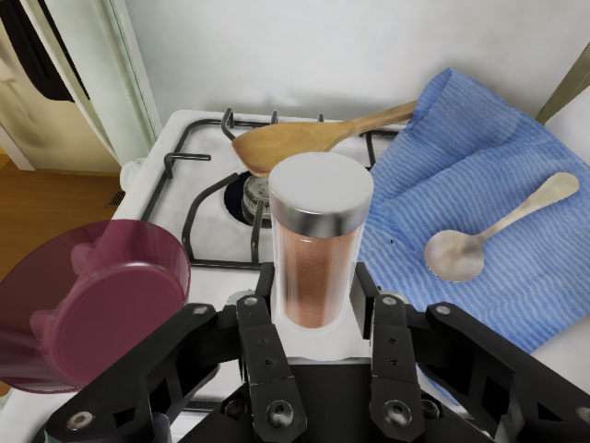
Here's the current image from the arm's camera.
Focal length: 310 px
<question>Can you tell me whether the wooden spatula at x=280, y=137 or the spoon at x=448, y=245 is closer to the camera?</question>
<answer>Looks like the spoon.</answer>
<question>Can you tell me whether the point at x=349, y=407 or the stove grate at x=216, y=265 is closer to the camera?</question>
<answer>Looks like the point at x=349, y=407.</answer>
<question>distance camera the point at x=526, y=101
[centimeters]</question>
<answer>Depth: 48.6 centimeters.</answer>
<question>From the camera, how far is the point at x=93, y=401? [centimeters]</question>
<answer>About 7.9 centimeters from the camera.</answer>
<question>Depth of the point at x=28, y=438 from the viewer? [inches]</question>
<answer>I'd estimate 7.4 inches.</answer>
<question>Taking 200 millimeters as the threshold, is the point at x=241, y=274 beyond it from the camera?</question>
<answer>Yes.</answer>
